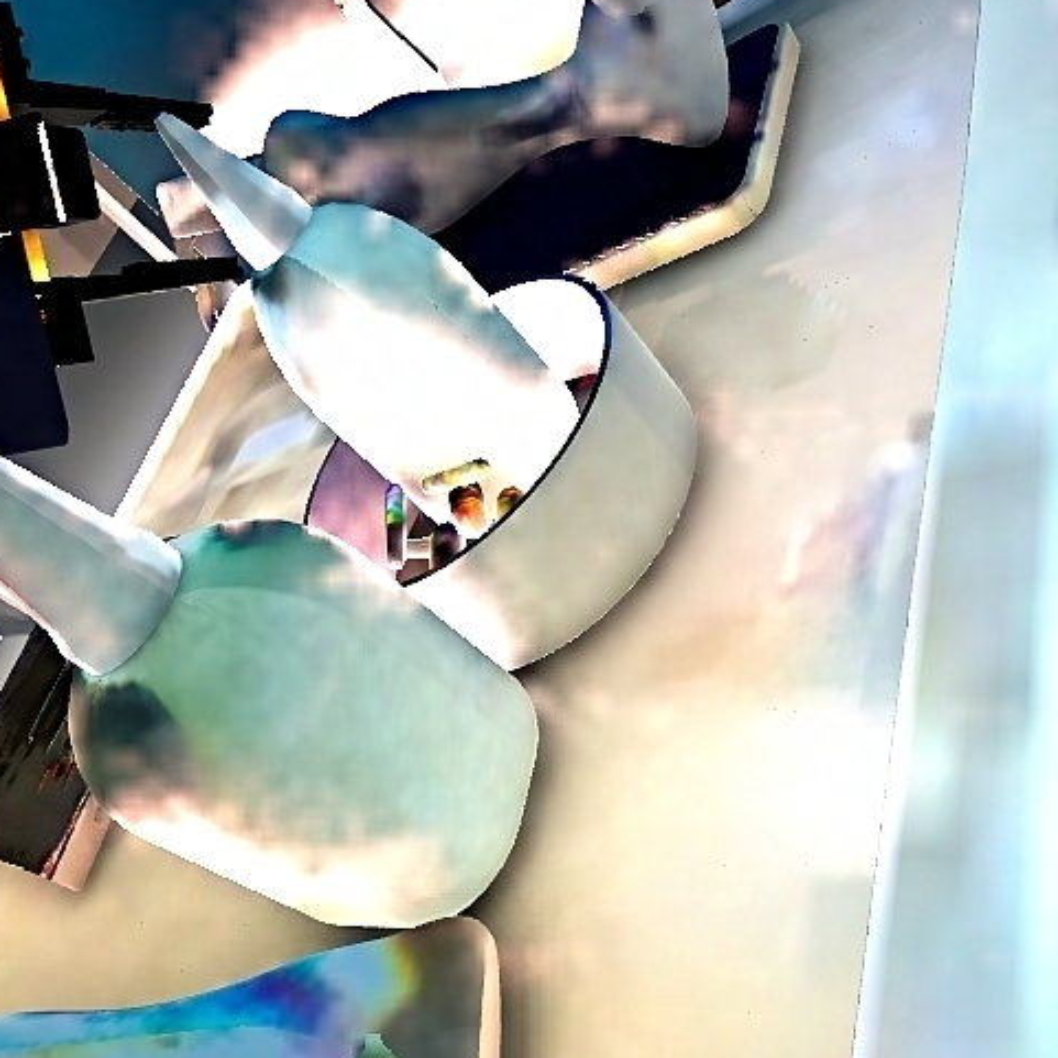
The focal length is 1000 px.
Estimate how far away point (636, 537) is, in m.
0.19
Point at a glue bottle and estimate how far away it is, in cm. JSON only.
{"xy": [287, 676], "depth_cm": 14.6}
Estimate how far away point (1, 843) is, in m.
0.30
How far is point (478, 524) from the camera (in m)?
0.20
